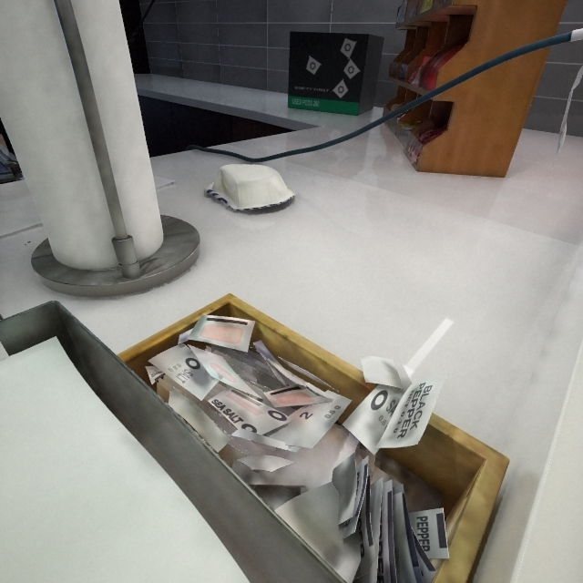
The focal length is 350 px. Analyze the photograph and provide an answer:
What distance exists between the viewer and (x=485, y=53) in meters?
0.603

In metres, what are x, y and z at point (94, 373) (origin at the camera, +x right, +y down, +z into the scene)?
(-0.088, 0.036, 0.154)

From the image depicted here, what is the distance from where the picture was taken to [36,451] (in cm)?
9.7

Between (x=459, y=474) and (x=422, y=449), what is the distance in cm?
1.8

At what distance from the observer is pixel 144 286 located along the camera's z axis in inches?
13.23

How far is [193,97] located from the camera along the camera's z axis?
1583 millimetres

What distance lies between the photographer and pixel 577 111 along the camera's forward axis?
1.137 m

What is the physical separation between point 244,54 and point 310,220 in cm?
192.7

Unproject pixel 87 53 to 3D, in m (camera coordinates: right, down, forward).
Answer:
(-0.148, -0.173, 0.251)

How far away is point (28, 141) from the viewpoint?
0.270m

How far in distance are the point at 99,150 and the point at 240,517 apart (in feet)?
0.867

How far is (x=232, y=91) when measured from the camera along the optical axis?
6.029 feet

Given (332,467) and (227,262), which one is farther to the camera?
(227,262)

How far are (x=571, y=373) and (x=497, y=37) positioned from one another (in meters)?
0.688

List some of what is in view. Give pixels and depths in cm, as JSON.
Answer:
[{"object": "pod carton", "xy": [348, 83], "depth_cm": 127.9}, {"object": "salt packet", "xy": [253, 412], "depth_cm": 16.9}, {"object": "silver paper towel holder", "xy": [168, 265], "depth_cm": 35.0}, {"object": "paper dish", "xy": [265, 179], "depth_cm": 51.8}, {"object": "white packet", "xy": [312, 416], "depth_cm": 16.7}]

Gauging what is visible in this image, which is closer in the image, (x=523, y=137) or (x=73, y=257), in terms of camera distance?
(x=73, y=257)

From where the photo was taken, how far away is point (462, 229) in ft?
1.630

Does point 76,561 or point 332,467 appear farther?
point 332,467
